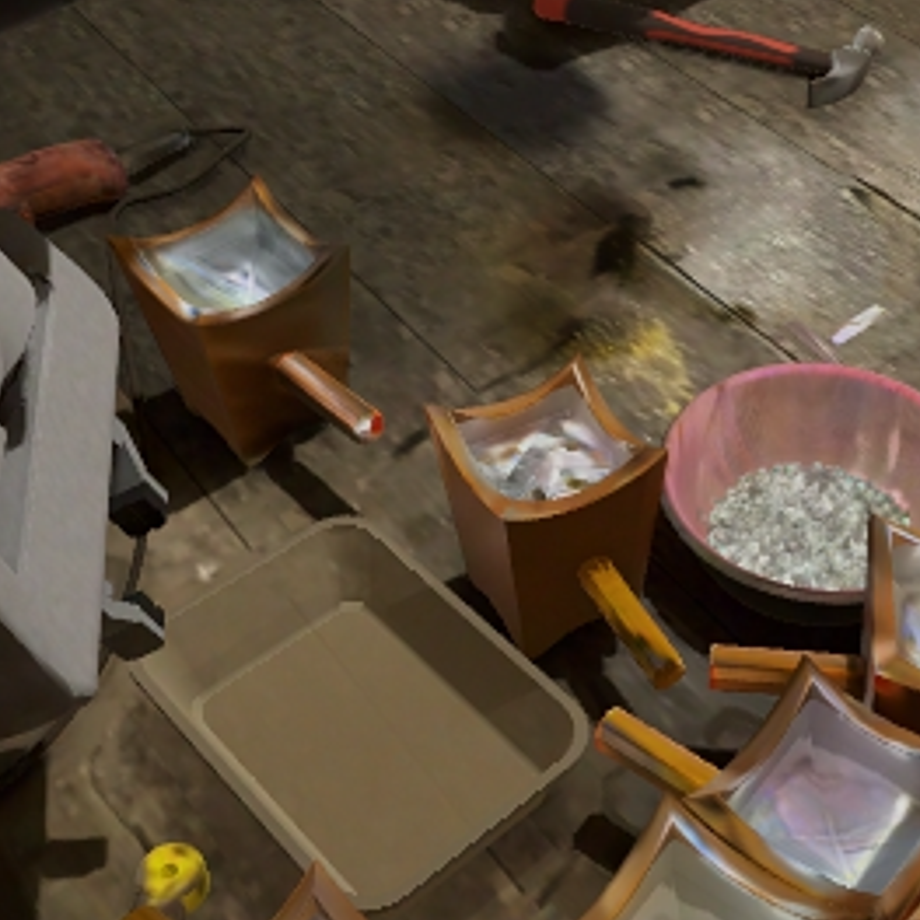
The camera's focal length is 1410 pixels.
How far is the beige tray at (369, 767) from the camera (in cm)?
65.8
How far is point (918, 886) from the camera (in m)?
0.523
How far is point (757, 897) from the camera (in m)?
0.517
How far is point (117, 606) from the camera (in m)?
0.486
